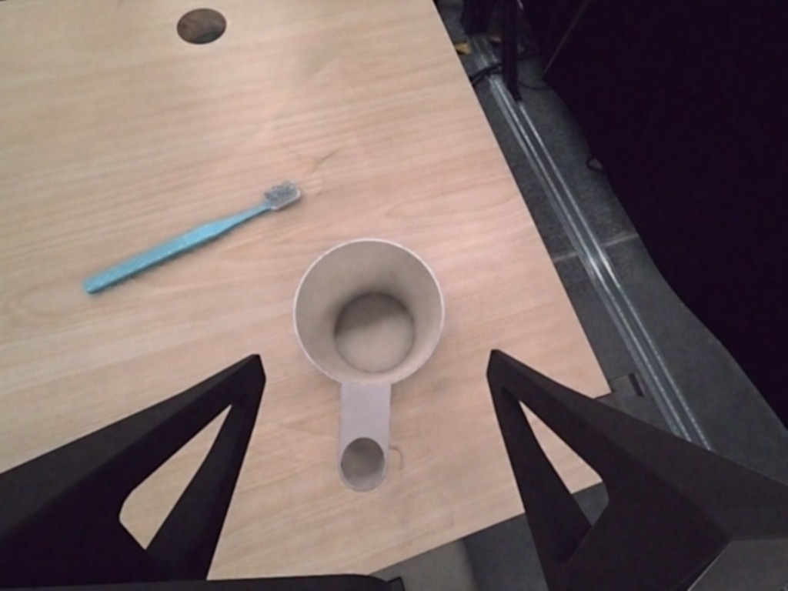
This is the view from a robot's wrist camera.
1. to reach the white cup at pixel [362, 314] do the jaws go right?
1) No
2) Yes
1
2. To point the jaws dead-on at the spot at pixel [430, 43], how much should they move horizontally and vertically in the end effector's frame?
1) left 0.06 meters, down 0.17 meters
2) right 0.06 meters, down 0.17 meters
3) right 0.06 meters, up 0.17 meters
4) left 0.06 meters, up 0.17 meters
3
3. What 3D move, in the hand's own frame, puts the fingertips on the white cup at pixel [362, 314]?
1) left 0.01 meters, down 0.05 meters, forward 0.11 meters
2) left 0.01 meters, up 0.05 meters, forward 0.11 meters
1
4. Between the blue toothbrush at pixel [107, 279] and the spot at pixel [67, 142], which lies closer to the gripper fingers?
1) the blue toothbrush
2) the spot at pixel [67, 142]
1
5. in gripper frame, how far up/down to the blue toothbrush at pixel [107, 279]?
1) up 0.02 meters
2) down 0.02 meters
2
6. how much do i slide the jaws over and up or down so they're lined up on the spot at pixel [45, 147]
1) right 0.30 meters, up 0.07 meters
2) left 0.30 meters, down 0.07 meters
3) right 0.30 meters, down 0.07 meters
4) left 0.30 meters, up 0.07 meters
4
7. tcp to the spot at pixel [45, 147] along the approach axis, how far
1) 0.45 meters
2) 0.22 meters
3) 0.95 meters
2
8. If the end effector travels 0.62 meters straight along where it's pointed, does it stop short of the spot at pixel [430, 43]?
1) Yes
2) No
2
